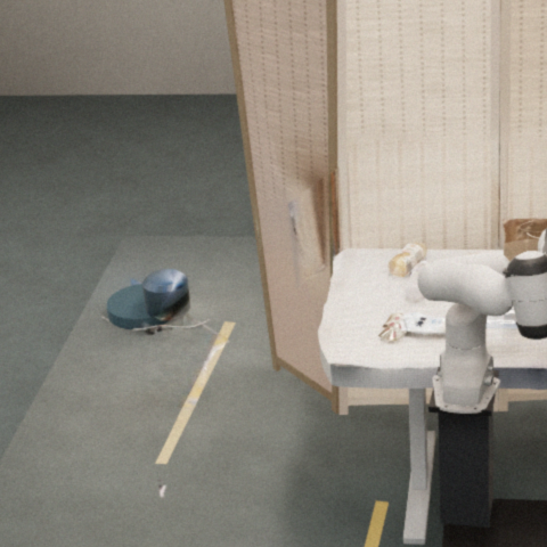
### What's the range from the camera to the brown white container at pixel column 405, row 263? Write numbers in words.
four hundred forty-one centimetres

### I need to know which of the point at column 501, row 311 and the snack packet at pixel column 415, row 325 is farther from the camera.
the snack packet at pixel column 415, row 325

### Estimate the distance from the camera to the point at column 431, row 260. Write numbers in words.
four hundred fifty-one centimetres

